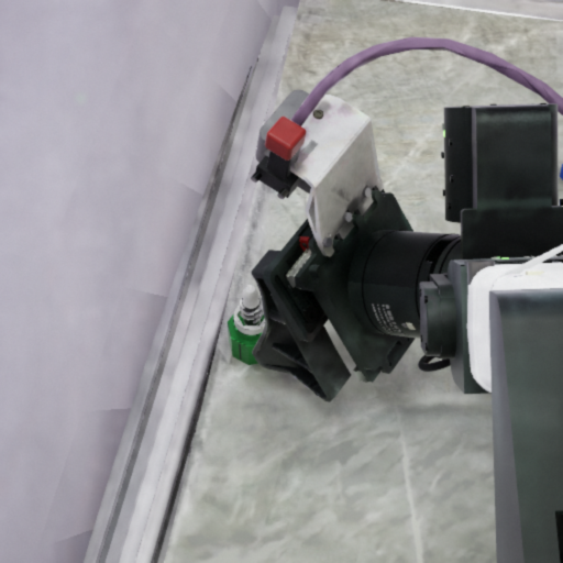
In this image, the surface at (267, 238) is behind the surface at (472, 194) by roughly 27.2 cm.
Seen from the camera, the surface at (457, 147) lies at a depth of 72.0 cm.
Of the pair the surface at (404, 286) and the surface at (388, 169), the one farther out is the surface at (388, 169).
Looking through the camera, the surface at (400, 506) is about 86.9 cm away.
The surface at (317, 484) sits 87.8 cm from the camera.
